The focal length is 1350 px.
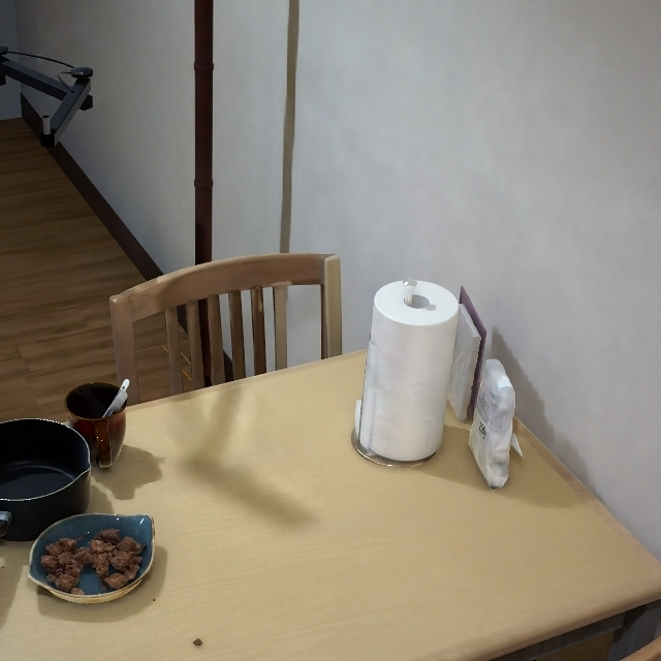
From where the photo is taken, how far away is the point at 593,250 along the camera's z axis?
2138mm

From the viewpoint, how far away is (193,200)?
3.707m

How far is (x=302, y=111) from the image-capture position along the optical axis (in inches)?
117.06

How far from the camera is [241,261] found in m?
2.627

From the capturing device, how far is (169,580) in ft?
6.680

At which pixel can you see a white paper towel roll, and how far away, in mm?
(410, 337), 2155 mm

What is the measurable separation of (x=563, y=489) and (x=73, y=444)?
814mm

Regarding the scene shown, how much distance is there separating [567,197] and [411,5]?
53.5cm

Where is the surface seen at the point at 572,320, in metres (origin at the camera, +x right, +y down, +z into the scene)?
(0.399, -0.016, 2.230)

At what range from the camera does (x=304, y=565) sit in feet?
6.822

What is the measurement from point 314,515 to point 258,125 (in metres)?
1.298

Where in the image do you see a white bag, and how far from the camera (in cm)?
[502,401], 219.0 cm

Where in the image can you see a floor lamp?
(201, 209)

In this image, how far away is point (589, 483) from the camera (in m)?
2.291

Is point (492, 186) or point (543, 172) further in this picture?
point (492, 186)

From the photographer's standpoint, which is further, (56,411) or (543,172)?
(56,411)

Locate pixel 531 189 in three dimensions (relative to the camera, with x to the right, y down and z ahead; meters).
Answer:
(0.335, -0.235, 2.254)

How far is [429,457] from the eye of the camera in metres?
2.310

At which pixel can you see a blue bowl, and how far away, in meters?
(79, 527), 2.096 meters

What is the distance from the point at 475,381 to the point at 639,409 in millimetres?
345

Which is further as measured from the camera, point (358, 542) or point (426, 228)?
point (426, 228)

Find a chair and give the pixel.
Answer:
[233, 269]
